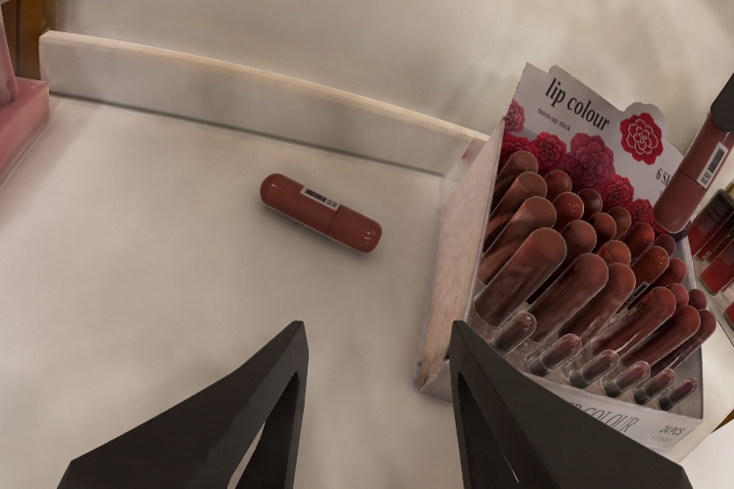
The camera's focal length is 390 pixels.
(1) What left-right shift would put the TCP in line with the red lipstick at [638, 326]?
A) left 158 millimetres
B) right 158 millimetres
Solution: B
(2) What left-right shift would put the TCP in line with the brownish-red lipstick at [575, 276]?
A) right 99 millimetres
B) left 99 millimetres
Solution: A
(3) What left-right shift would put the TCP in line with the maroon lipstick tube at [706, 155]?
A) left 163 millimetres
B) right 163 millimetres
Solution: B
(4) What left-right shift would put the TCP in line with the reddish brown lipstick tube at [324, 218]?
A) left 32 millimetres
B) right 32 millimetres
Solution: A
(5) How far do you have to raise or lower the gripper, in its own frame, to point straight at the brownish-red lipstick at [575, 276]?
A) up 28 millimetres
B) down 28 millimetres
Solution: B
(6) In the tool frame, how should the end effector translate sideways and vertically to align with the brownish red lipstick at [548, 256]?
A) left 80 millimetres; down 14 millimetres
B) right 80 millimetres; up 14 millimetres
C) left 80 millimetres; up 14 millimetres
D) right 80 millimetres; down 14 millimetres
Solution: D
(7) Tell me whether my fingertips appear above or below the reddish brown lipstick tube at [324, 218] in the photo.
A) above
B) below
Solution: B
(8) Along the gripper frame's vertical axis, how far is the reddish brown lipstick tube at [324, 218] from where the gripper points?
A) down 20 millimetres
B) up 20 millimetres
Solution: A
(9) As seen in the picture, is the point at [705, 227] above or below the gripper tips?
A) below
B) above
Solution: B
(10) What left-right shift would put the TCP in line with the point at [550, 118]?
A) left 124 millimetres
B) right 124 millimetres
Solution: B
